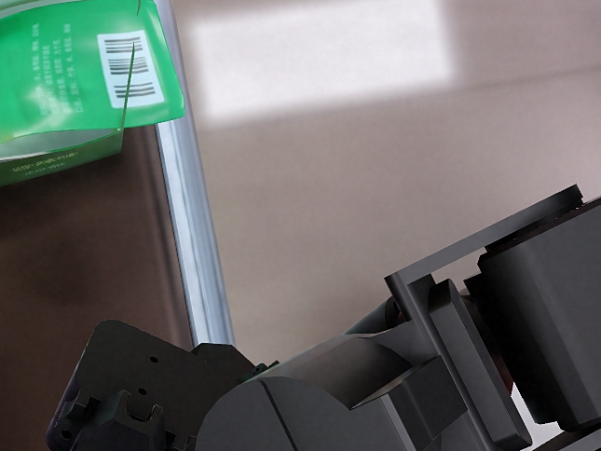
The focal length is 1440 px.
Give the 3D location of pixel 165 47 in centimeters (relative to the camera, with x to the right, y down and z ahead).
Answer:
(-6.0, -7.9, 63.6)

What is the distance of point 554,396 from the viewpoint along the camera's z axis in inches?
17.67

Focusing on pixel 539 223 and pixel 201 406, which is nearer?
pixel 539 223

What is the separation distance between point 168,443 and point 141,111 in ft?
0.65

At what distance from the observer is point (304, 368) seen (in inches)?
16.24

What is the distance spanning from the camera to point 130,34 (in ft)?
2.09

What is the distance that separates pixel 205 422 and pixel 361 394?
0.150 ft

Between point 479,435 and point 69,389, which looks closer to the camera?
point 479,435

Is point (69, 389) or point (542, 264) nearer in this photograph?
point (542, 264)

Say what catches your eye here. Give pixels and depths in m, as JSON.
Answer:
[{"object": "sachet", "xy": [0, 75], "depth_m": 0.635}]

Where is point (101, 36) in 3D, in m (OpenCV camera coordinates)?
(-0.089, -0.084, 0.638)

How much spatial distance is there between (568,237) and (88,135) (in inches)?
12.96

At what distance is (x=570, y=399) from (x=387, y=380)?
2.41 inches

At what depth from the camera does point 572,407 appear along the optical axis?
445 millimetres

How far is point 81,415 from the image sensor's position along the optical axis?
1.573ft

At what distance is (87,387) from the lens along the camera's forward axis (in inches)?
19.14

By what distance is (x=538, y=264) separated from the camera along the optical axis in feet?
1.45

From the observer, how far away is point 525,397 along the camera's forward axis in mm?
463
